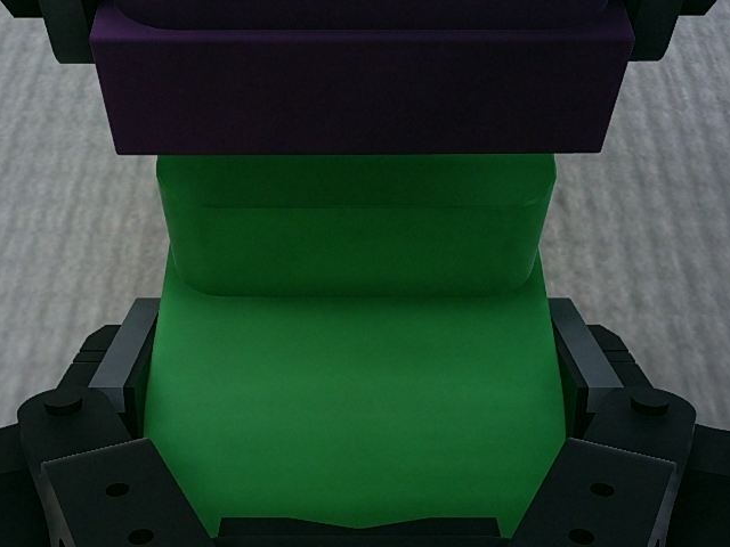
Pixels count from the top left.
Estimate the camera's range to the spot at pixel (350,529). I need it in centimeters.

10.4 cm

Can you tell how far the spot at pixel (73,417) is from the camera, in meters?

0.122 m

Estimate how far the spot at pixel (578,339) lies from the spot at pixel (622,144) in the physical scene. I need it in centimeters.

16.2 cm

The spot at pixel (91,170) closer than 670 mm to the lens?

yes

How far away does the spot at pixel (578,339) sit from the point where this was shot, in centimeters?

14.9 cm

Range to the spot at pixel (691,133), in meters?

0.299 m

